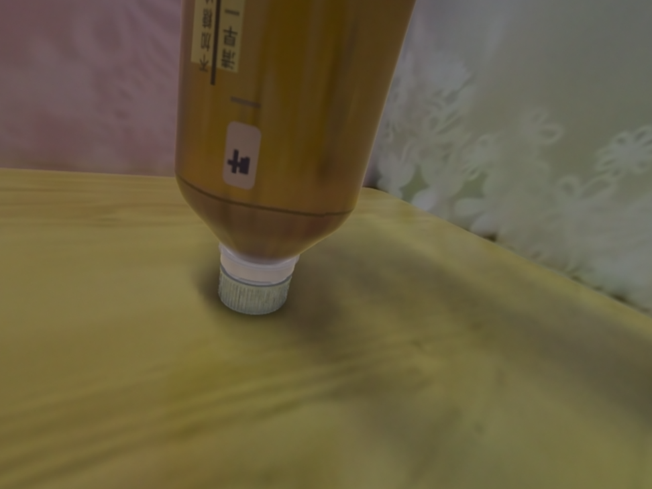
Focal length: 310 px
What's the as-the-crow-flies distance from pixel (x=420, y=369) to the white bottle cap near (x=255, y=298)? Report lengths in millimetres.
About 68 millimetres.
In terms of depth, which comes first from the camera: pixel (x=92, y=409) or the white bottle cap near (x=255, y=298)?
Pixel (x=92, y=409).
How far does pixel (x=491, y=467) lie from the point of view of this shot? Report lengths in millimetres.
About 88 millimetres.
